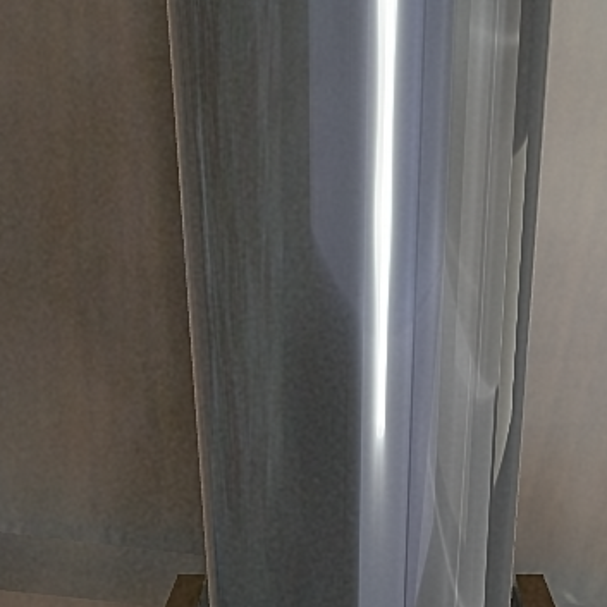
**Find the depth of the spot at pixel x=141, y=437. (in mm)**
The camera is 200 mm from the spot at pixel x=141, y=437.

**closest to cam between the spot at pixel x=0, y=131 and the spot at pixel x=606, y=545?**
the spot at pixel x=0, y=131

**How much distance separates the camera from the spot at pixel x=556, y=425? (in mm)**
193 mm, roughly.

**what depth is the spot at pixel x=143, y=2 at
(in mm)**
Estimated at 166 mm.

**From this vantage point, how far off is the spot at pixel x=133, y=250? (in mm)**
It's roughly 184 mm from the lens.

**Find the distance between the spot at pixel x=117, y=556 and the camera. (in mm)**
Approximately 211 mm.

